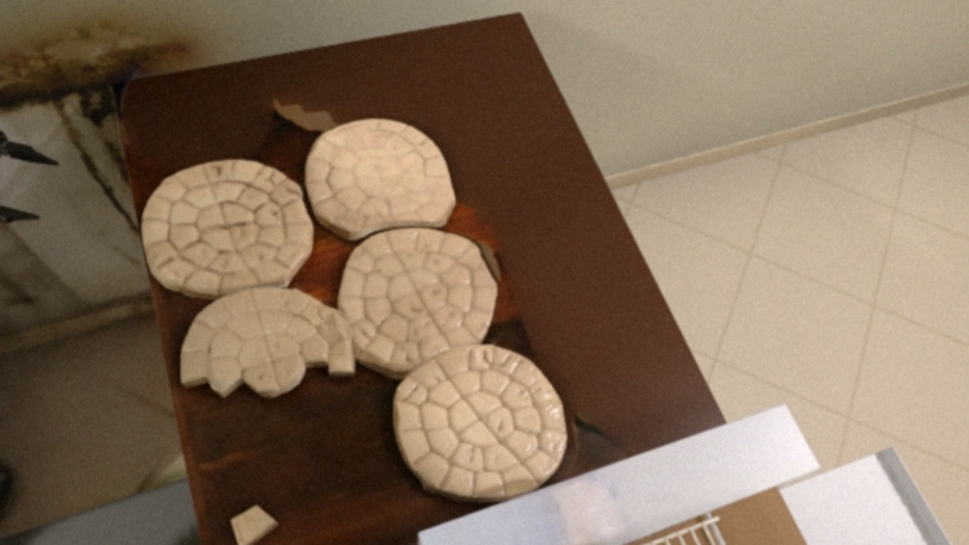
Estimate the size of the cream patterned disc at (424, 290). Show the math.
Real size ≈ 25.4 cm
Opposite edges: (350, 324), (484, 263)
Size in pixels = sqrt((484 - 350)^2 + (324 - 263)^2) = 147 px
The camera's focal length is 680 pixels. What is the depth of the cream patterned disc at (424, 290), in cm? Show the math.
Distance from the camera = focal length * real size / size in pixels = 680 * 25.4 / 147 = 117.5 cm
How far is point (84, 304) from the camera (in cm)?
188.7
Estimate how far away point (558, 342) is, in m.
1.152
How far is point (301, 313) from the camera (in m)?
1.105
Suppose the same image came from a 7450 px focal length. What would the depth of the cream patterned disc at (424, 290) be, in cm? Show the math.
Distance from the camera = focal length * real size / size in pixels = 7450 * 25.4 / 147 = 1287.3 cm
